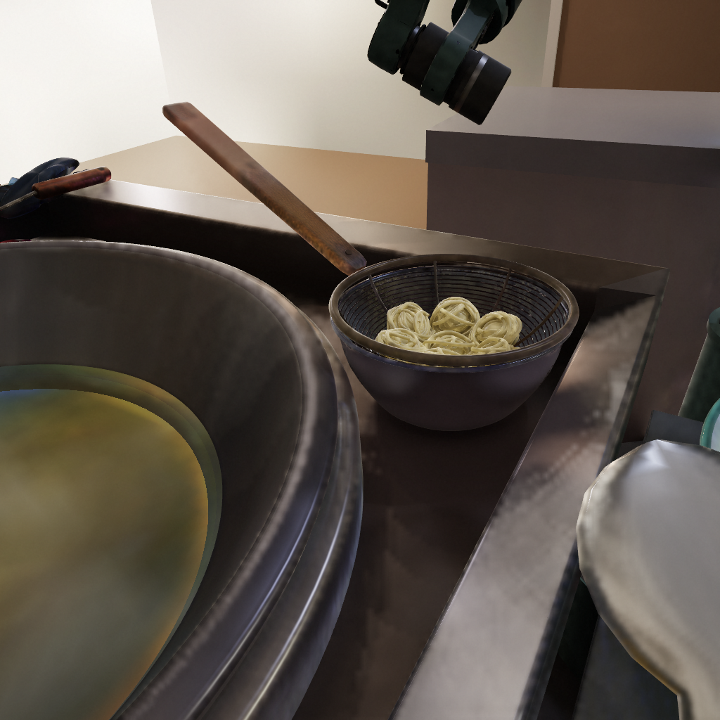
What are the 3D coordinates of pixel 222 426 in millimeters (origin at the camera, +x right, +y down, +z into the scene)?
(-119, 57, 514)

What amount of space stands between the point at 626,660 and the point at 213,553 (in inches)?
10.42

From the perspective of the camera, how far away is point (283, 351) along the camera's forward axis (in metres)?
0.460

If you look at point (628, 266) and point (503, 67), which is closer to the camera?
point (628, 266)

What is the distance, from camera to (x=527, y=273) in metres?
0.487

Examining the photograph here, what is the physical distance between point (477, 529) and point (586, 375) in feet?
0.477

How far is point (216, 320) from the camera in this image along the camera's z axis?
56.0cm

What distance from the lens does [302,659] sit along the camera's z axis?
0.271m

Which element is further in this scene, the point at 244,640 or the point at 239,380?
the point at 239,380

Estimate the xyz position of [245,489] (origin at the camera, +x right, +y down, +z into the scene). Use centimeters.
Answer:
(-8.2, 9.2, 42.6)

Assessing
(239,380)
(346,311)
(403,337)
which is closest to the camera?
(403,337)

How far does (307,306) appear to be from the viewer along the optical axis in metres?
0.644

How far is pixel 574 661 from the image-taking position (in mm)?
993

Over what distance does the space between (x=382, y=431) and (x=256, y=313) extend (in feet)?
0.510

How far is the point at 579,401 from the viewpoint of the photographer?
398 mm

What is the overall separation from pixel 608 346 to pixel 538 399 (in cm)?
6.7

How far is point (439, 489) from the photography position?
0.393 metres
